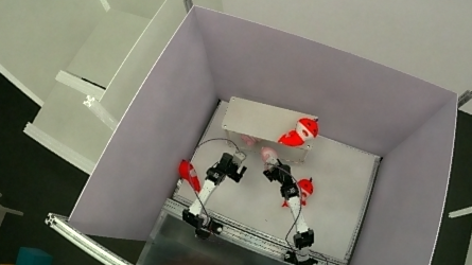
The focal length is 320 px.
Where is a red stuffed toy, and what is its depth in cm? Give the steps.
Pixel: (309, 128)
Opposite edges: (289, 146), (316, 118)
Size in the image = √((316 - 289)² + (146 - 118)²) = 39 px
Actual size ≈ 20.7 cm
Distance from the camera = focal length × actual size / size in the image = 320 × 20.7 / 39 = 169.8 cm
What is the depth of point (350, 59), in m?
1.270
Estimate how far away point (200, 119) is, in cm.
201.8
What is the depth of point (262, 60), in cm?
155.7
